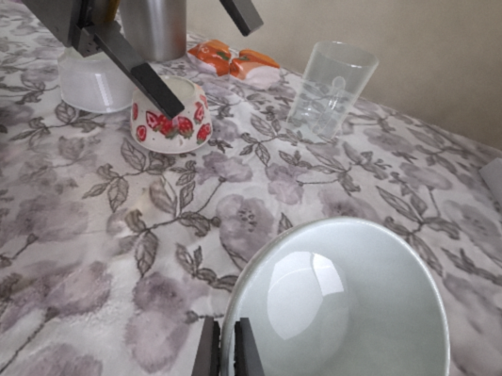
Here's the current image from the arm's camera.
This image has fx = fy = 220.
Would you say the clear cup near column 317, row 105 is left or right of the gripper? right
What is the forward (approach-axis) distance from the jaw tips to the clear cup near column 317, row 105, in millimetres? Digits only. 193
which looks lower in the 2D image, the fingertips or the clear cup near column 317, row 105 the fingertips
